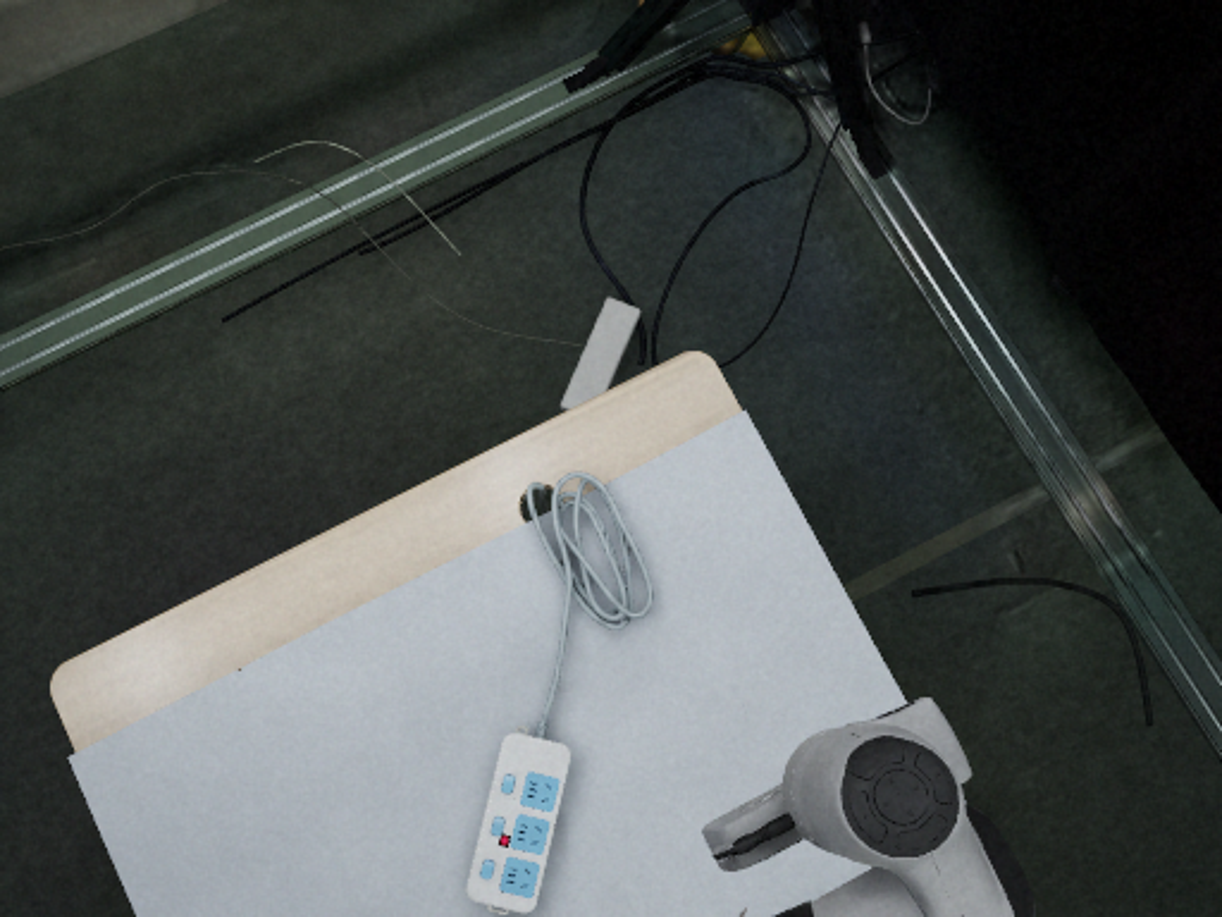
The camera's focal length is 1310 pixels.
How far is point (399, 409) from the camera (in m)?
2.098
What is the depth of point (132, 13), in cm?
224.0
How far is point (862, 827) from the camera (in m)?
0.768
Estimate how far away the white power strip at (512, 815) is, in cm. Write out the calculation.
Actual span ≈ 6.8 cm
Endpoints: (487, 809), (553, 826)
Span in pixels = √((553 - 487)² + (826 - 809)²) = 68 px
Distance from the camera = focal length × actual span / span in pixels = 1310 × 6.8 / 68 = 131.0 cm
